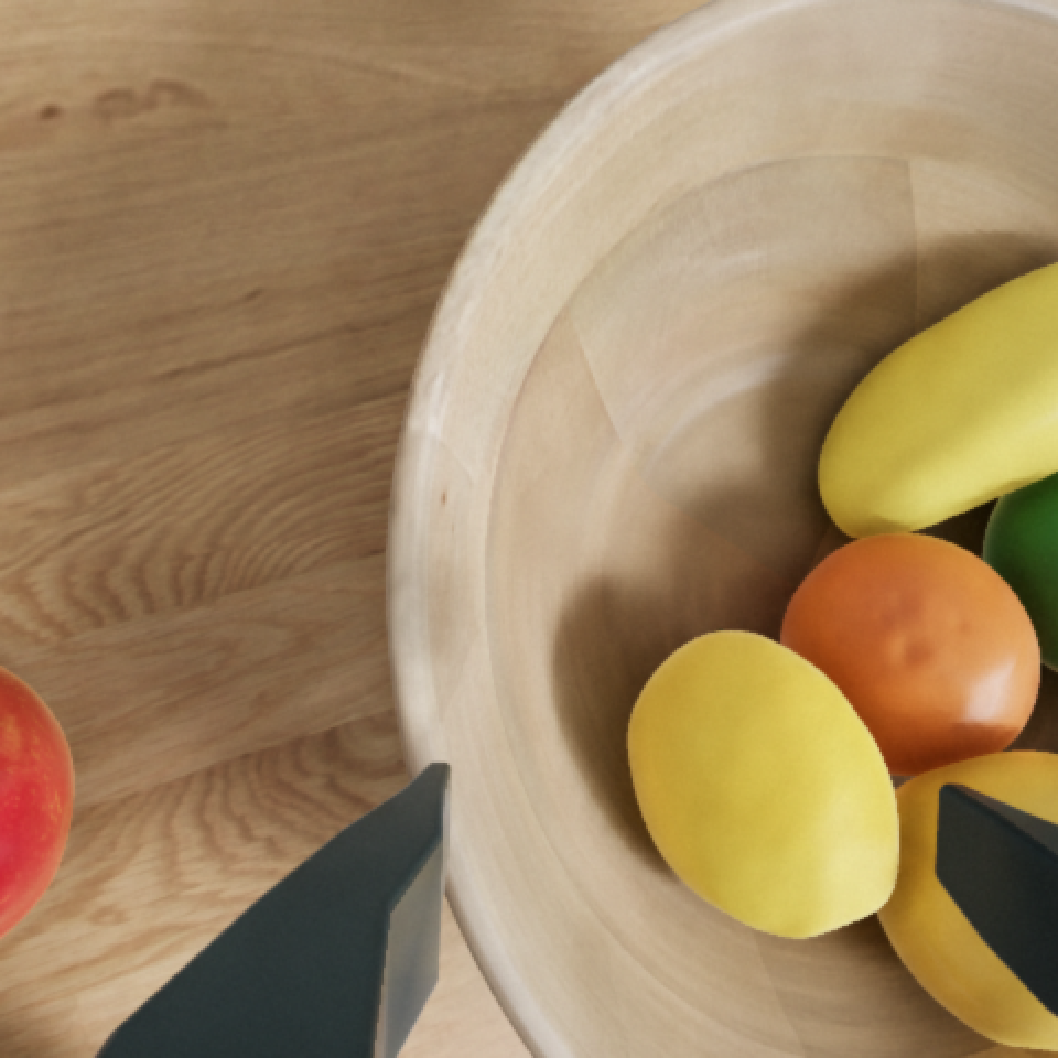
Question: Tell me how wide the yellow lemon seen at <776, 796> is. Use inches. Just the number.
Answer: 2.5

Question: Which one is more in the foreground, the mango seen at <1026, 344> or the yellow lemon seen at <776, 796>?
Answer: yellow lemon

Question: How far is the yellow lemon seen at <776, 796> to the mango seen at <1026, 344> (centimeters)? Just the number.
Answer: 15.7

